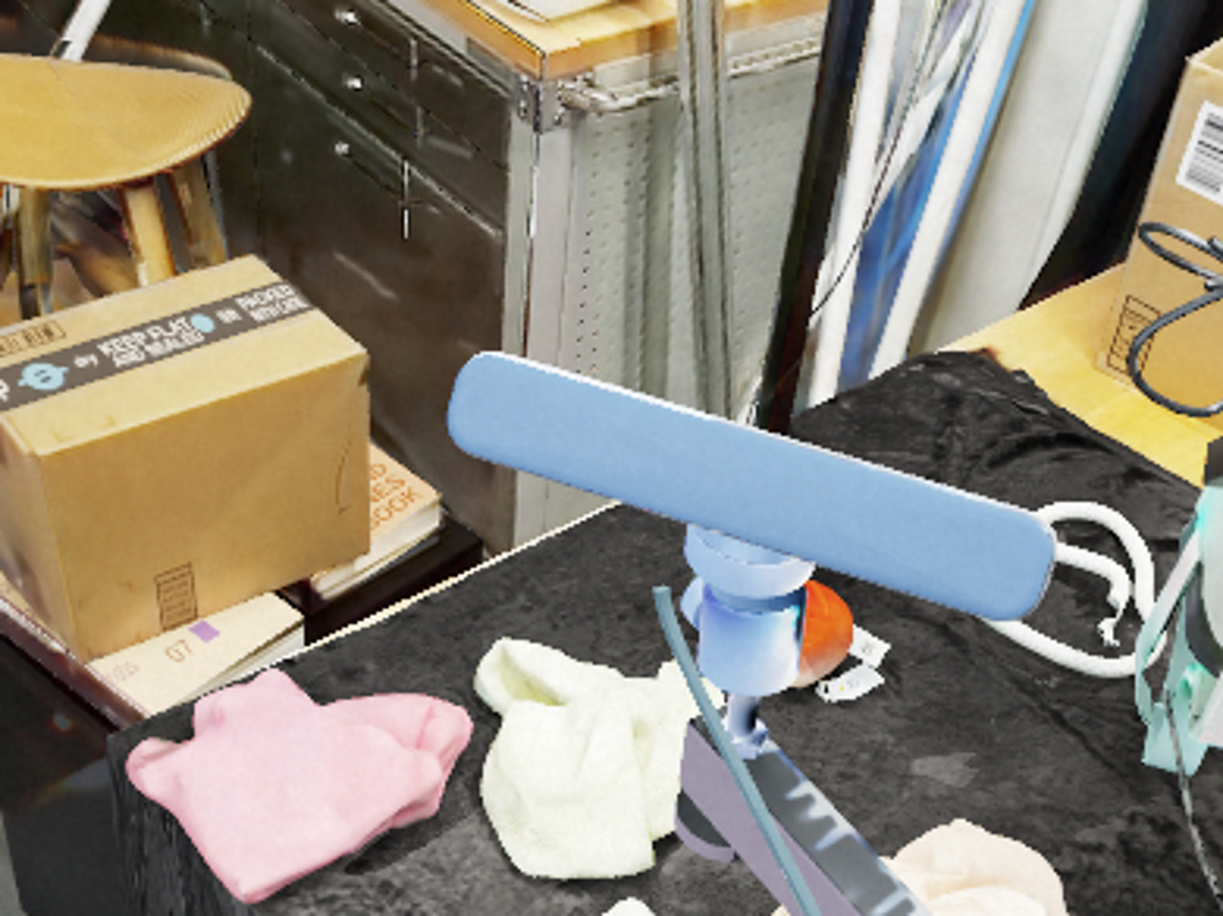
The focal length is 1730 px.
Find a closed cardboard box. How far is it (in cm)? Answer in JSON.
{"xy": [127, 456], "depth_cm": 156.5}
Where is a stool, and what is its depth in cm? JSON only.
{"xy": [26, 98], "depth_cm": 206.7}
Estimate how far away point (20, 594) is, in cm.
171.9
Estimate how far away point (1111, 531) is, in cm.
145.9
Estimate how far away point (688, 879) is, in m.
1.133
